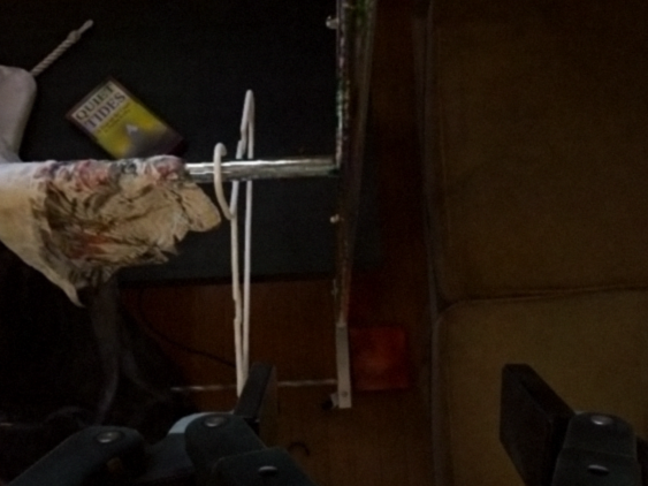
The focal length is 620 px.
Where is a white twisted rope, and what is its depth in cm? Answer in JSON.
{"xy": [74, 39], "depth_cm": 109.9}
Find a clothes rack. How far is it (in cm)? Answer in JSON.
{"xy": [353, 90], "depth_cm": 46.2}
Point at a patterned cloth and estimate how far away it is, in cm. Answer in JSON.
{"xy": [101, 241], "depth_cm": 76.5}
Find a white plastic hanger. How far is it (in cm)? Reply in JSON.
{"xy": [228, 213], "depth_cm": 64.5}
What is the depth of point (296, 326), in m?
1.443
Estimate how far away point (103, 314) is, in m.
0.998
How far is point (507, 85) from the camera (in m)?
1.079
